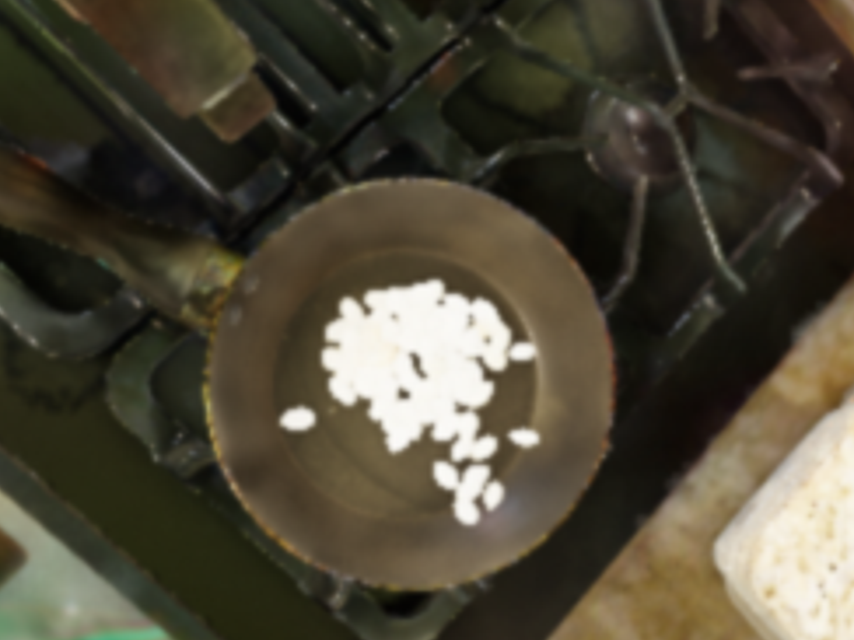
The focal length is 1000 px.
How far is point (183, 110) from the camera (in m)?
0.277
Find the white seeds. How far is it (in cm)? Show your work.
Position in the image: (358, 358)
Endpoints: (403, 446), (424, 283)
Span in pixels = sqrt((424 - 403)**2 + (446 - 283)**2) = 164 px
Physical span ~ 8.6 cm
Distance from the camera = focal length * physical span / span in pixels = 1000 * 8.6 / 164 = 52.4 cm
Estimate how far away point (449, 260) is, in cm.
53.7
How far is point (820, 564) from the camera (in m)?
0.625
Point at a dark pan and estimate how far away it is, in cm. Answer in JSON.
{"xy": [334, 250], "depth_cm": 51.0}
